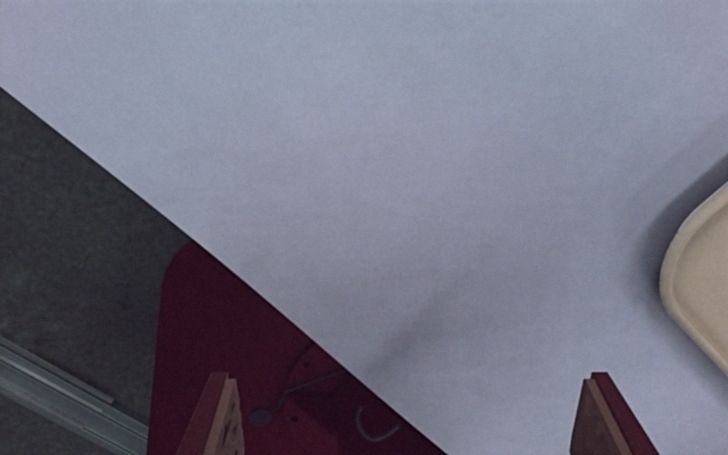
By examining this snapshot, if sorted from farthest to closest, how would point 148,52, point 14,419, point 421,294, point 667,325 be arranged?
point 14,419 → point 667,325 → point 421,294 → point 148,52

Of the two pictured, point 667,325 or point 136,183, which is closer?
point 136,183

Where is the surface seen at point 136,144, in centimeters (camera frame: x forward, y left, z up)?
(19.5, 7.2, 2.6)

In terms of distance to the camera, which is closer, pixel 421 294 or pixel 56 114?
pixel 56 114

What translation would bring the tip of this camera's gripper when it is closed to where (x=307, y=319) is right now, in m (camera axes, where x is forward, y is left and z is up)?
(0.093, 0.031, 0.008)

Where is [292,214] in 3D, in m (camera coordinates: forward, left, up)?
(0.213, 0.025, 0.005)

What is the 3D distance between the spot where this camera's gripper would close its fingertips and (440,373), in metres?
0.12

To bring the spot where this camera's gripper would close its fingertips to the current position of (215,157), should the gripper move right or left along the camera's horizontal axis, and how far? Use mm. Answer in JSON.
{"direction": "left", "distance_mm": 58}

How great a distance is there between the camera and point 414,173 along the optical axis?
0.701 ft

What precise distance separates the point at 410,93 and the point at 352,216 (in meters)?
0.05

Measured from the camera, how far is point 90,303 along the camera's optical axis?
94.0cm

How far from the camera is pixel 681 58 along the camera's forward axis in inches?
8.26

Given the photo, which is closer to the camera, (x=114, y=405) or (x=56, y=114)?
(x=56, y=114)

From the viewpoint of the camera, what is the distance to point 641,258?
244 mm

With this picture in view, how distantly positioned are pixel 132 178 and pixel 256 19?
0.07 meters

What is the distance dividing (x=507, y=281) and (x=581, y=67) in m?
0.08

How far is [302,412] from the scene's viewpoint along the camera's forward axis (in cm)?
77.6

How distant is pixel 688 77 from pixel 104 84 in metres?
0.19

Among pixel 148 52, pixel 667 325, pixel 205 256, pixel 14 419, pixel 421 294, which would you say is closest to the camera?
pixel 148 52

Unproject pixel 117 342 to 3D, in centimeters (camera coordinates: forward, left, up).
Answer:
(97.7, 39.0, -18.1)

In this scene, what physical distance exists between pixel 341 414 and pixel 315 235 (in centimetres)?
54.3

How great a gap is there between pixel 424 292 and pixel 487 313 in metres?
0.03

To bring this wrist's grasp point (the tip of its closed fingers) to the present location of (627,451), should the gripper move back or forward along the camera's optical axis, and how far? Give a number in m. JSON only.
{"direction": "back", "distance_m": 0.024}

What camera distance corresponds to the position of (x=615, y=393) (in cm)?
12.9

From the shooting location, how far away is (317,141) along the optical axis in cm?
20.4

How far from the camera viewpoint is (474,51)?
198mm

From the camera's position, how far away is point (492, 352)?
25.3cm
